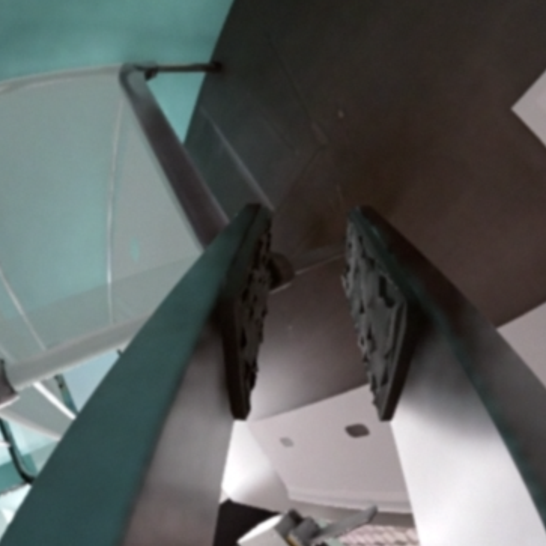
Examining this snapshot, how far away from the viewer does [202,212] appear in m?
0.216

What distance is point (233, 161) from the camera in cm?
38.0

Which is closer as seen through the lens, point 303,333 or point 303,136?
point 303,136

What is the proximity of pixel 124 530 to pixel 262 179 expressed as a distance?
1.163 feet

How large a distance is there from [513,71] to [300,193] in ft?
0.701

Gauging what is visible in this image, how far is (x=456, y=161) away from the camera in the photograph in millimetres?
190

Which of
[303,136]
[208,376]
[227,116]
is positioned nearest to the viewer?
[208,376]

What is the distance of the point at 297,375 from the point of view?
41.0 cm

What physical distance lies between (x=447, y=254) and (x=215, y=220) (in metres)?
0.161

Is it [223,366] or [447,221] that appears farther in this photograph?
[447,221]

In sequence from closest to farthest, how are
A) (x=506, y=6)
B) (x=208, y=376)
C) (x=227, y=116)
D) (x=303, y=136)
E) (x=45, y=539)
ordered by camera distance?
(x=45, y=539) → (x=208, y=376) → (x=506, y=6) → (x=303, y=136) → (x=227, y=116)

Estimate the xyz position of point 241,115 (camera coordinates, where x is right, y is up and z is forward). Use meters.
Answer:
(-0.036, 0.174, 0.345)

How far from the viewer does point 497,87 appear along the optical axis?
151 mm

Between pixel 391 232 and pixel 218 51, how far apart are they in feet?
1.274

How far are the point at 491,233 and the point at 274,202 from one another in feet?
0.712

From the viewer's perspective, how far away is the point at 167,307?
0.038m

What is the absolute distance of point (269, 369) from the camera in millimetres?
458

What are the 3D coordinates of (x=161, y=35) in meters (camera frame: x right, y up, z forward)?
(-0.127, 0.262, 0.297)

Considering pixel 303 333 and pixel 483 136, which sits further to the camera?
pixel 303 333

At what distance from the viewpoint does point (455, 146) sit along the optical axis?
0.187 meters

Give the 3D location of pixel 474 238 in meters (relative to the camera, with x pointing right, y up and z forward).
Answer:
(0.133, 0.024, 0.196)

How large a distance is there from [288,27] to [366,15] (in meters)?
0.087

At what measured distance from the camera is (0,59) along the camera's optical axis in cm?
20.5
